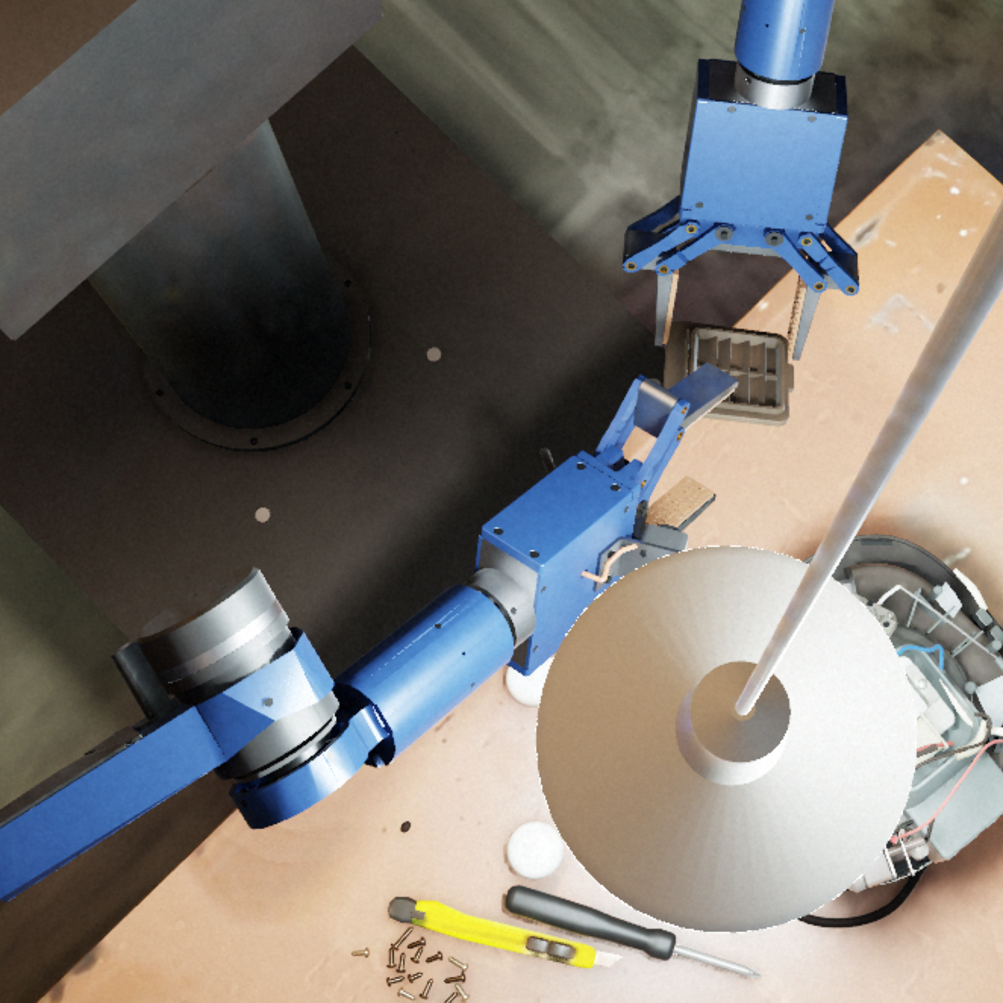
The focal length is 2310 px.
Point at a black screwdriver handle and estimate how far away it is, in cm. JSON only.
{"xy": [590, 920], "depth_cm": 154.7}
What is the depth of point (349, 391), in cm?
194.7
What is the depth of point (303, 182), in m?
2.008
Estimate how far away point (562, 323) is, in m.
1.991
